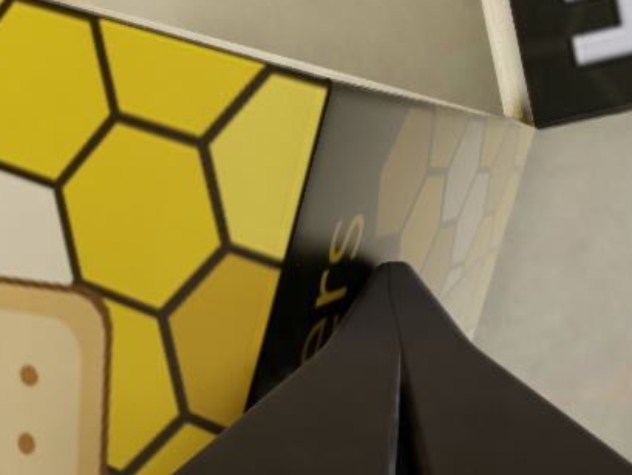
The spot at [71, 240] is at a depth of 10.0 centimetres.
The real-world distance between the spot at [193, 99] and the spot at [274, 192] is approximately 1.3 centimetres.
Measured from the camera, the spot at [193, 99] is 9.2 centimetres away.
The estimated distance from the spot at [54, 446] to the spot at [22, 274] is 2.0 centimetres.
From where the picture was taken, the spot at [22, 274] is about 10.3 centimetres away.
